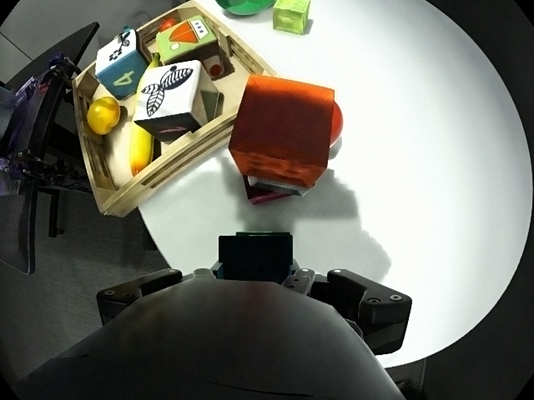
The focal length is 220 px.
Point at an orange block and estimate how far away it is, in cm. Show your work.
Location: (301, 132)
Endpoints: (235, 120), (330, 140)
Size in the image = sqrt((330 - 235)**2 + (140 - 120)**2) = 97 px
Physical size ~ 5.4 cm
Distance = focal length * physical size / size in the image = 220 * 5.4 / 97 = 12.2 cm
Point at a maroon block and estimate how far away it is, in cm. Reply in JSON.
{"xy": [255, 192], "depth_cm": 22.0}
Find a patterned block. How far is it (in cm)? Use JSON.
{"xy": [133, 56], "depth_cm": 23.1}
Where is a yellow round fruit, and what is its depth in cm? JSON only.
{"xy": [100, 109], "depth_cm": 24.2}
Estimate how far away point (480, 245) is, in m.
0.254
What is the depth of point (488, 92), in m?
0.304
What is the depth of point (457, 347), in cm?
59.9
